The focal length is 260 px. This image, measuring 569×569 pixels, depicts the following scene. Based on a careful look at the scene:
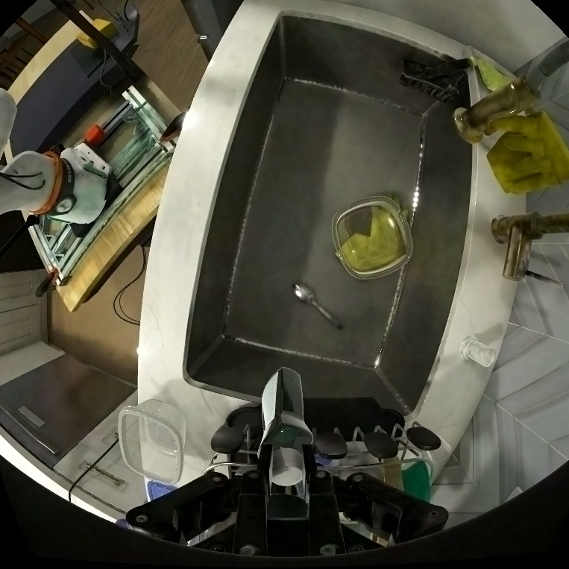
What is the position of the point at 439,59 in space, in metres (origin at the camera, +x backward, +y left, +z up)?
(-0.320, -0.319, 0.463)

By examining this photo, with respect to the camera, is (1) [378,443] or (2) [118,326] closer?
(1) [378,443]

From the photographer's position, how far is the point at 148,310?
0.363 m

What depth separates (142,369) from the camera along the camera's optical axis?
0.374 m

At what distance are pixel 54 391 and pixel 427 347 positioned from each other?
5.192 ft

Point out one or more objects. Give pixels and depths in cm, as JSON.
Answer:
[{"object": "yellow glove", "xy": [546, 165], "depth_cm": 14.9}, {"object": "clear container", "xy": [145, 424], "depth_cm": 38.0}, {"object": "square tub", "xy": [376, 220], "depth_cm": 55.9}]

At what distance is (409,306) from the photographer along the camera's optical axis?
523 millimetres

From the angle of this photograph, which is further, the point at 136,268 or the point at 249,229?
the point at 136,268

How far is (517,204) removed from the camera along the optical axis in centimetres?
33.0

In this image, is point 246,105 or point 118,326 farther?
point 118,326

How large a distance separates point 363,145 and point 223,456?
737 mm

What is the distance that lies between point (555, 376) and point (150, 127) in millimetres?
914

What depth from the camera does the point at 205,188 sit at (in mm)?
342

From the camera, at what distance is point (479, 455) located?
1.015ft

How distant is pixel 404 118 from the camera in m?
0.538

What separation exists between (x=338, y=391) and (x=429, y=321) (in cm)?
21.9

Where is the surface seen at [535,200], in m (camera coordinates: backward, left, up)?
(-0.301, -0.466, 0.157)

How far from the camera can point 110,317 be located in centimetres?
134.1
